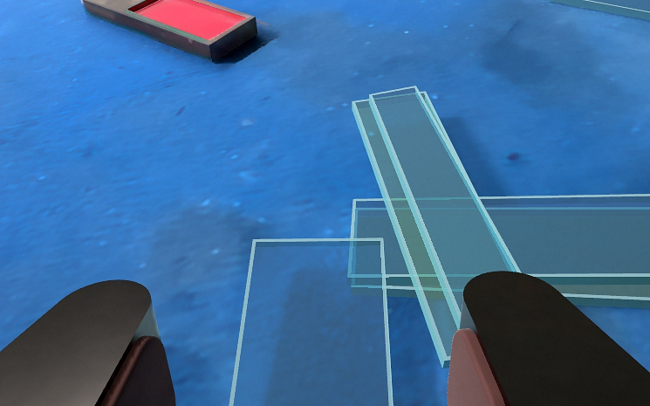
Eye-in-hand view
From where this photo was taken, how far away is the surface at (296, 56) (inches)? Answer: 13.2 in
is the camera less than 7.4 in away from the surface at (456, 390) Answer: yes
Give me the depth of the surface at (332, 11). In inches, please. Answer: 14.8 in
